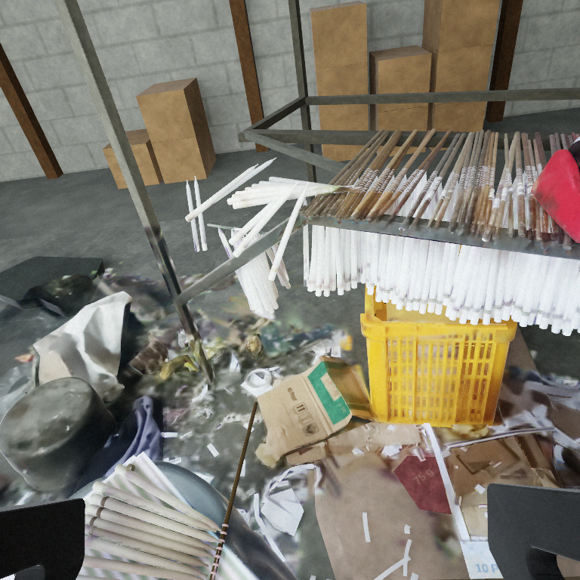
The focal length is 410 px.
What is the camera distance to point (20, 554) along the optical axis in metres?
0.068

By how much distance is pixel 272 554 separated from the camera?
618 millimetres

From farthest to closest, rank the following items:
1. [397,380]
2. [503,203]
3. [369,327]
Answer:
[397,380], [369,327], [503,203]

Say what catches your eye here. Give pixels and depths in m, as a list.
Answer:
- dark grey rack (131, 170): 0.876 m
- dark grey cylinder (53, 411): 1.068 m
- cardboard box (318, 406): 1.127 m
- white sack (107, 327): 1.405 m
- yellow plastic crate (500, 334): 0.844 m

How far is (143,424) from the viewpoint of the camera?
45.53 inches

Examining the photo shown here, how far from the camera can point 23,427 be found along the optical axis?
103.7cm

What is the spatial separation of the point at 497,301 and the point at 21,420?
1.166m

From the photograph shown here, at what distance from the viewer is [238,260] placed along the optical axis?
885 mm

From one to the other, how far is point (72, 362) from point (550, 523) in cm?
146.2

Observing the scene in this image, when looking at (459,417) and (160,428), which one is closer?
(459,417)

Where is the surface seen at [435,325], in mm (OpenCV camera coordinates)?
(310, 76, 864)

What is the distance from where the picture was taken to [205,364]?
4.051 ft

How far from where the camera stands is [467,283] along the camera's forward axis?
2.378 feet

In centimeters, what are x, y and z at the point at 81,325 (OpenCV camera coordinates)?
(-73.0, 12.5, 141.7)

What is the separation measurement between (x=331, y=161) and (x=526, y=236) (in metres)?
0.468

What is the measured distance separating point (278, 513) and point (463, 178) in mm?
824

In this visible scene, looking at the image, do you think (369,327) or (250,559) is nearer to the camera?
(250,559)

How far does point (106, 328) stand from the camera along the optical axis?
4.604ft
